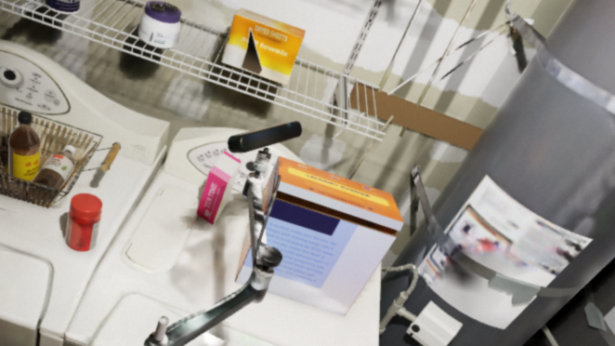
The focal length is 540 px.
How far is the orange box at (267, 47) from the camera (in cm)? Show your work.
Real size ≈ 17.9 cm
Endpoints: (228, 33), (296, 58)
Size in the image = √((296 - 228)² + (58 - 33)²) = 72 px
Depth = focal length · real size / size in the image = 540 · 17.9 / 72 = 134.2 cm
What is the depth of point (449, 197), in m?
1.520
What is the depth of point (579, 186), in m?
1.225
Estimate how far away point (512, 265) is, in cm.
138.7
